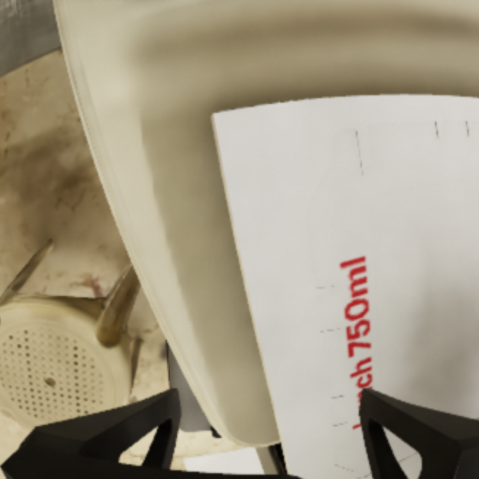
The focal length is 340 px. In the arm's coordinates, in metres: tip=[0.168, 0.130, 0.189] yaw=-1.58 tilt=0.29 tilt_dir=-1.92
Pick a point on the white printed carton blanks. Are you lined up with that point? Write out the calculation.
White printed carton blanks: pixel (453, 289)
Going straight down, the gripper lands at: (233, 316)
Offset right in the picture ≈ 0.151 m
Offset up in the picture ≈ 0.016 m
Picture right, in the arm's axes = (cos(yaw), sin(yaw)) = (cos(-1.58), sin(-1.58)) = (-0.009, -1.000)
Picture up, in the arm's axes = (-sin(yaw), cos(yaw)) = (1.000, -0.009)
Move = offset right × picture right + offset up × picture up = 0.151 × (-0.009, -1.000) + 0.016 × (1.000, -0.009) = (0.015, -0.151) m
Target = tip + move = (0.168, 0.130) + (0.015, -0.151) = (0.183, -0.021) m
Distance to move = √(0.015² + (-0.151)²) = 0.152 m
Lined up (within 0.02 m)? 0.152 ≥ 0.02, so no
